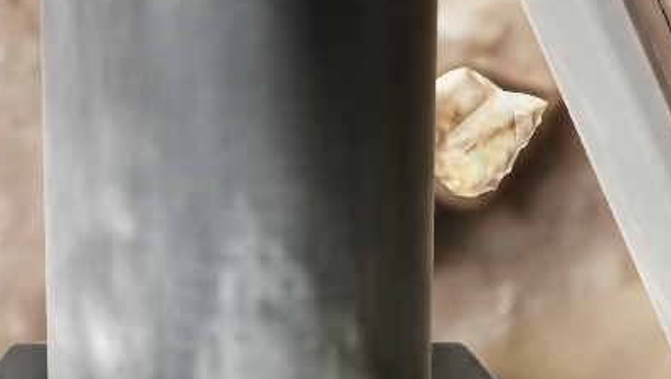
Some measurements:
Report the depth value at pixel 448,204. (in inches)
15.8in
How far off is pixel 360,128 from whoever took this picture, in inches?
3.0in
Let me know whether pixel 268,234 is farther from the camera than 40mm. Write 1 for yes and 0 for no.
1
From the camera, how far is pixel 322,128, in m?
0.075m
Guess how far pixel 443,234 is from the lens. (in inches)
15.9in
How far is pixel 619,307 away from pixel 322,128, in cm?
36.3cm
